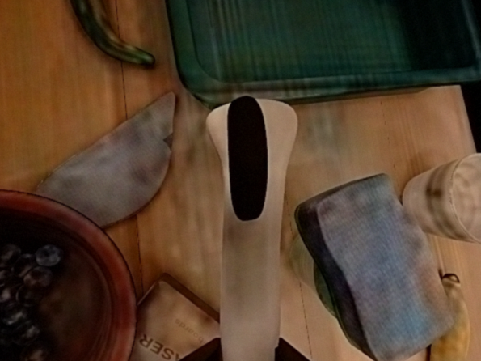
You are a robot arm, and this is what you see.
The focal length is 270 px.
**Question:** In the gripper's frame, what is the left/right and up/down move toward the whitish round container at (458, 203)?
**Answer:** Right by 9.8 inches, up by 1.2 inches

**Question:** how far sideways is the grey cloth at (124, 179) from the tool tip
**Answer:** Left by 4.6 inches

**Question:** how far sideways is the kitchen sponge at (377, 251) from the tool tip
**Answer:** Right by 3.1 inches

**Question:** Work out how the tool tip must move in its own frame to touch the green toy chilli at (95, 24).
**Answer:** Left by 5.7 inches, up by 8.0 inches, forward by 5.2 inches

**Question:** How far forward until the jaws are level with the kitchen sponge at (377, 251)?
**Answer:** 2.2 inches

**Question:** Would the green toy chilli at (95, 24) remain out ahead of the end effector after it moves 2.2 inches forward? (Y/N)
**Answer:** Y

